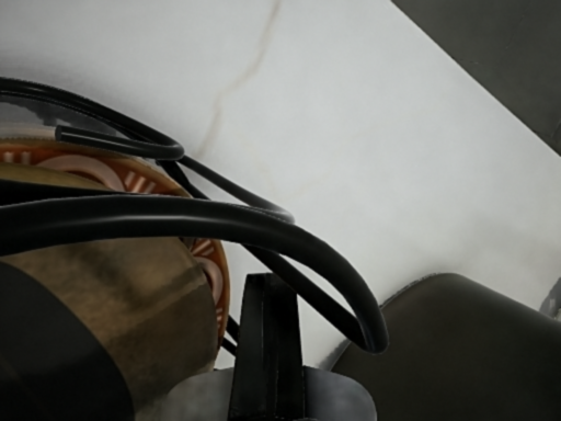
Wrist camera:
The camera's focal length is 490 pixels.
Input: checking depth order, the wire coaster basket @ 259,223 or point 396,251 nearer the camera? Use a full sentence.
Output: Depth-wise, of the wire coaster basket @ 259,223 and point 396,251, the nearer is the wire coaster basket @ 259,223.
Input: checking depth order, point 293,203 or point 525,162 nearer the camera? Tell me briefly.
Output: Depth-wise, of point 293,203 and point 525,162, the nearer is point 293,203.
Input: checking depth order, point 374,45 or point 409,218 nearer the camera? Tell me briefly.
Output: Depth-wise, of point 374,45 and point 409,218, the nearer is point 374,45.
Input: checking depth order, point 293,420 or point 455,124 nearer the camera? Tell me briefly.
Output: Depth-wise, of point 293,420 and point 455,124, the nearer is point 293,420.
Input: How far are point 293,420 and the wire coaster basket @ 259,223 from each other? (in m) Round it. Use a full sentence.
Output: The direct distance between point 293,420 and the wire coaster basket @ 259,223 works out to 0.04m.
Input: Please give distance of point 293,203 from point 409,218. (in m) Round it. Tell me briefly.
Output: Measured point to point, point 293,203 and point 409,218 are 0.07m apart.
